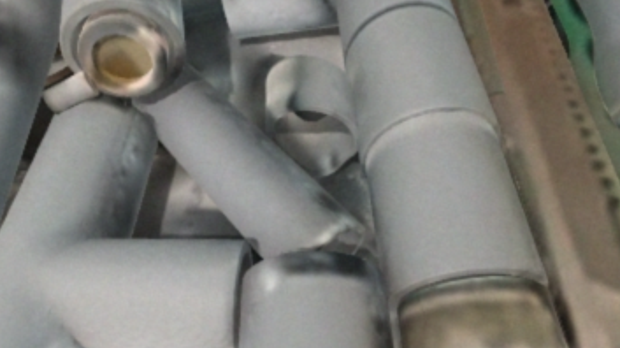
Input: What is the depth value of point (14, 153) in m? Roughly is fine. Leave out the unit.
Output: 0.09
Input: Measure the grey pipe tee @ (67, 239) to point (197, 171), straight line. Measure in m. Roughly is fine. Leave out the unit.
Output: 0.03
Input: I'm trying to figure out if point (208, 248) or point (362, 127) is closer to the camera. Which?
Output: point (208, 248)
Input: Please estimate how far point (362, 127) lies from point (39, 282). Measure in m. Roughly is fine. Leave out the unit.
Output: 0.07
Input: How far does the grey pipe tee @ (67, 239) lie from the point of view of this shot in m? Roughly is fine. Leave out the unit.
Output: 0.08
